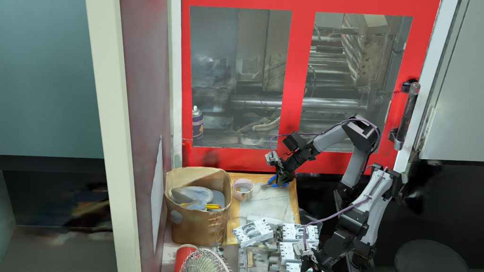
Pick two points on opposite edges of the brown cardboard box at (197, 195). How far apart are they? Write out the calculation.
Real size: about 29.9 cm
Endpoints: (197, 166), (197, 245)
Size in the image = 245 - 166 = 79 px
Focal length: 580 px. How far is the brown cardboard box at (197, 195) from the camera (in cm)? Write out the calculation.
Depth = focal length * real size / size in the image = 580 * 29.9 / 79 = 219.5 cm
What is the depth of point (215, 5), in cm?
204.0
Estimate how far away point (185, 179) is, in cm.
226.0
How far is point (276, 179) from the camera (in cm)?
241.5
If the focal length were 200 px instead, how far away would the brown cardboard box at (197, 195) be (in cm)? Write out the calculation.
Depth = focal length * real size / size in the image = 200 * 29.9 / 79 = 75.7 cm
